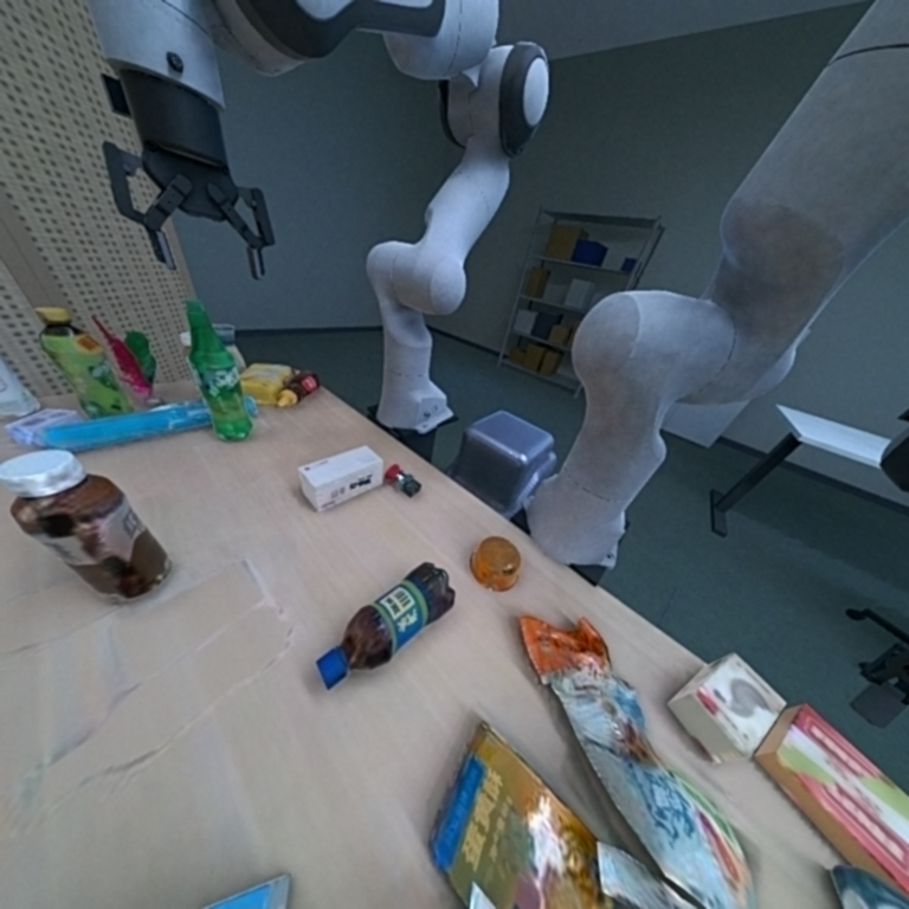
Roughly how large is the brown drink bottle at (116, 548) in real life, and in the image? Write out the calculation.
True size ~ 15.0 cm
Opposite edges: (51, 493), (160, 584)
Size in the image = sqrt((160 - 51)**2 + (584 - 493)**2) = 142 px
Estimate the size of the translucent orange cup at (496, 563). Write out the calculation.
True size ~ 7.7 cm
Opposite edges: (470, 563), (520, 563)
Size in the image = 520 - 470 = 50 px
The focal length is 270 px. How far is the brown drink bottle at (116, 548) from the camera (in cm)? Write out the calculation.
Depth = focal length * true size / size in the image = 270 * 15.0 / 142 = 28.5 cm
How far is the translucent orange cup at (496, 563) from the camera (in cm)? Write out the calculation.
Depth = focal length * true size / size in the image = 270 * 7.7 / 50 = 41.6 cm
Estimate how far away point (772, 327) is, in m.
0.254
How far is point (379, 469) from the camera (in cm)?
50.8
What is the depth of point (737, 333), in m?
0.267
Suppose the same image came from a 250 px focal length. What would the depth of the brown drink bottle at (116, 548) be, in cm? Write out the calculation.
Depth = focal length * true size / size in the image = 250 * 15.0 / 142 = 26.4 cm
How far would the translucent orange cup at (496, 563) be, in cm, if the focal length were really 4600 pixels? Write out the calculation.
Depth = focal length * true size / size in the image = 4600 * 7.7 / 50 = 708.4 cm
